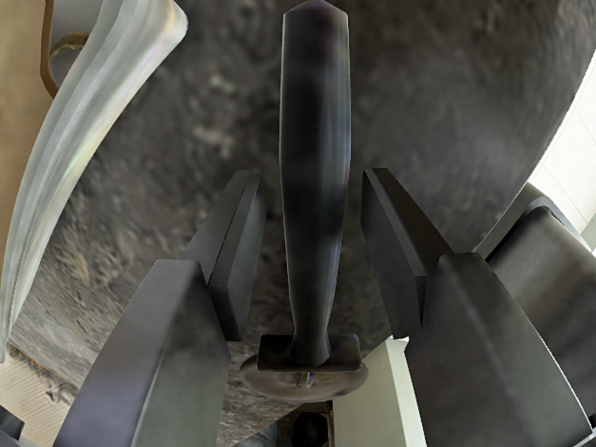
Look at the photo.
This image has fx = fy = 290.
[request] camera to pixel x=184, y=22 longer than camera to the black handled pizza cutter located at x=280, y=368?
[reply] No.
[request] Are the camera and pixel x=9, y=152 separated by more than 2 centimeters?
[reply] Yes.
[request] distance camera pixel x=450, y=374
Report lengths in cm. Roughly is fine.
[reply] 3
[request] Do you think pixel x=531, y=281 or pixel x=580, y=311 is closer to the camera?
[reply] pixel x=580, y=311
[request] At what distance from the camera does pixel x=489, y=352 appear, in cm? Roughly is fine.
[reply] 2
